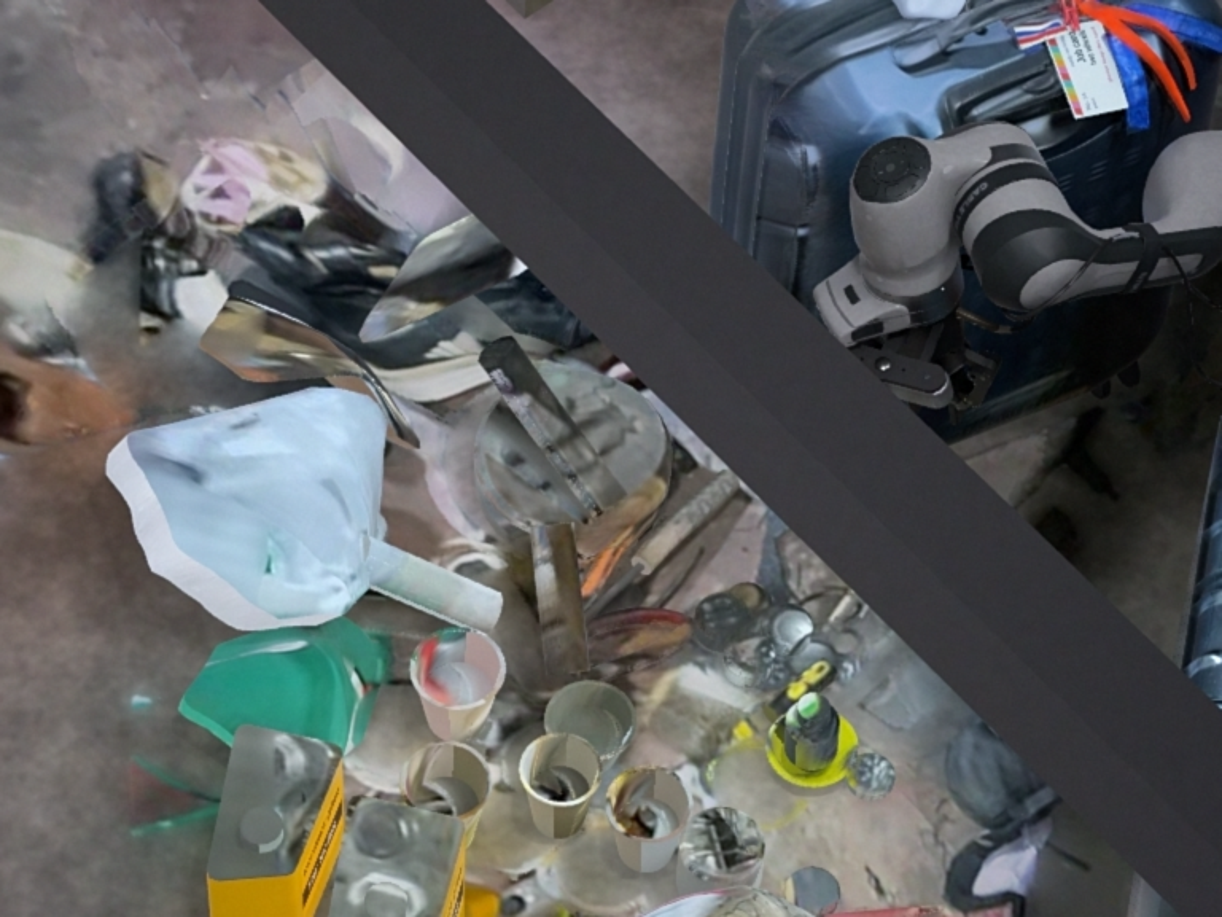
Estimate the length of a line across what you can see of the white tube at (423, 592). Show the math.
Physical size ≈ 4.5 cm
Edge pixels: (417, 607), (436, 565)
Apparent size = √((436 − 417)² + (607 − 565)²) = 46 px
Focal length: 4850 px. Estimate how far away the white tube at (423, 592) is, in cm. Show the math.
Distance from the camera = focal length × physical size ÷ apparent size = 4850 × 4.5 ÷ 46 = 474.5 cm
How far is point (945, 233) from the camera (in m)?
4.237
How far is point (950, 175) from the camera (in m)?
4.206
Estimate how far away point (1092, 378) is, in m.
4.825
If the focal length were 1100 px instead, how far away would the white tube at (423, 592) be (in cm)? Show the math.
Distance from the camera = focal length × physical size ÷ apparent size = 1100 × 4.5 ÷ 46 = 107.6 cm
